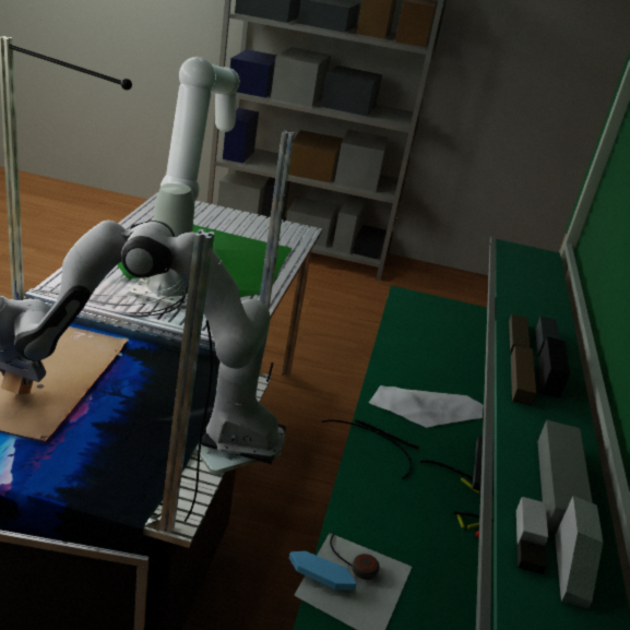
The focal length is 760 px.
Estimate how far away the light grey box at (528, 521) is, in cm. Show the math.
True size ≈ 6.0 cm
Opposite edges: (516, 521), (546, 521)
Size in the image = 546 − 516 = 30 px
Distance = focal length × true size / size in the image = 760 × 6.0 / 30 = 152.0 cm
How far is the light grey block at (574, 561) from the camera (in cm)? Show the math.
True size ≈ 20.6 cm
Opposite edges: (567, 602), (586, 501)
Size in the image = √((586 − 567)² + (602 − 501)²) = 103 px
Distance = focal length × true size / size in the image = 760 × 20.6 / 103 = 152.0 cm
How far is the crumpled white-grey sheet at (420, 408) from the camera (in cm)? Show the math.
True size ≈ 37.1 cm
Opposite edges: (369, 402), (482, 416)
Size in the image = √((482 − 369)² + (416 − 402)²) = 114 px
Distance = focal length × true size / size in the image = 760 × 37.1 / 114 = 247.3 cm
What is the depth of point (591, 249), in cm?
265.2
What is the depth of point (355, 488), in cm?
206.8
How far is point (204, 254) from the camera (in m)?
1.43
